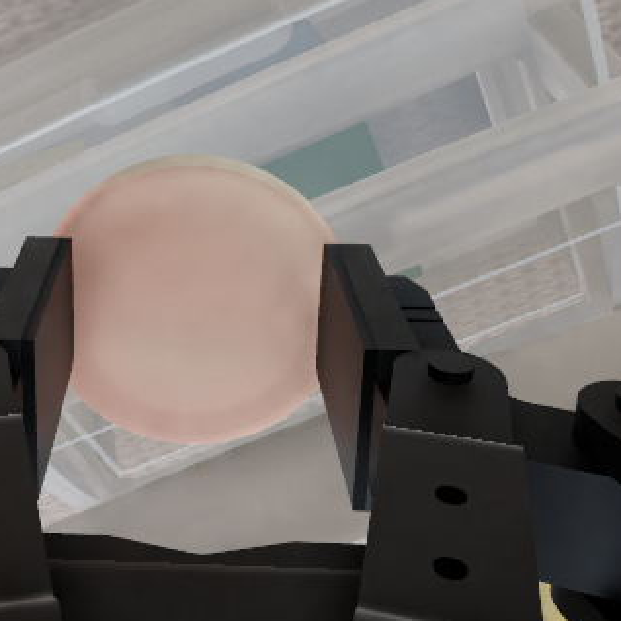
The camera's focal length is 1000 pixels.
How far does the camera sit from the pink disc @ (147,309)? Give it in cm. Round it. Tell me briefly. About 16 centimetres from the camera.
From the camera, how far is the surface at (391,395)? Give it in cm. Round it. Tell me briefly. Looks like 11 centimetres.
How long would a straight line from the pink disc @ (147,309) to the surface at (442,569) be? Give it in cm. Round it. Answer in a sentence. I'd say 9 centimetres.
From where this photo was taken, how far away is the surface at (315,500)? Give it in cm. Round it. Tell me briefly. Roughly 18 centimetres.
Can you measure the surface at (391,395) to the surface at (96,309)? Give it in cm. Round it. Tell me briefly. Just about 6 centimetres.
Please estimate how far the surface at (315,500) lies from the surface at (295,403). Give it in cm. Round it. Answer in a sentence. It's about 3 centimetres.
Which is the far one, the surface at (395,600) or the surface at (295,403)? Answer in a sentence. The surface at (295,403) lies farther out.
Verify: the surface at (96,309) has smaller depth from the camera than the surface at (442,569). No
